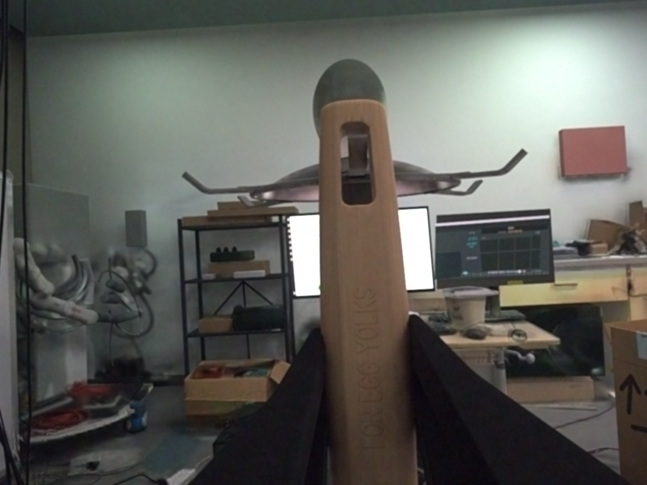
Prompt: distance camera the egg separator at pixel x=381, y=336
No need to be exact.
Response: 0.1 m.

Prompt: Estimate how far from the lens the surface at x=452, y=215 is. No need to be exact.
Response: 1.9 m.

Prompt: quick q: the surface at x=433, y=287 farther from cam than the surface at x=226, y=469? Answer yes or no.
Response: Yes.

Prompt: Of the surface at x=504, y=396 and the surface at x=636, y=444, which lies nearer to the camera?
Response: The surface at x=504, y=396.

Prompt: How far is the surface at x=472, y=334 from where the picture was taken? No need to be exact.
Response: 1.5 m.

